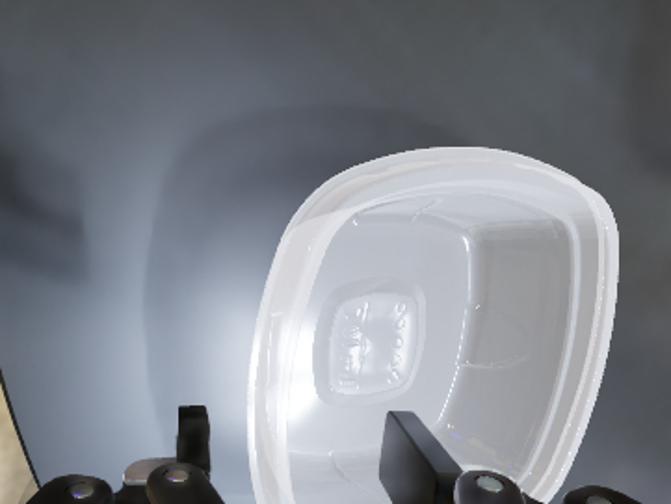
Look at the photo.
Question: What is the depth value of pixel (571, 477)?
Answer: 41.1 centimetres

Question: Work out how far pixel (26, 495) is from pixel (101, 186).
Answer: 94.2 centimetres

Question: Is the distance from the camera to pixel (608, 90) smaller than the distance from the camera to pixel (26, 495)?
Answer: yes

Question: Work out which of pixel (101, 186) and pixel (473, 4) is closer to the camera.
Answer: pixel (101, 186)

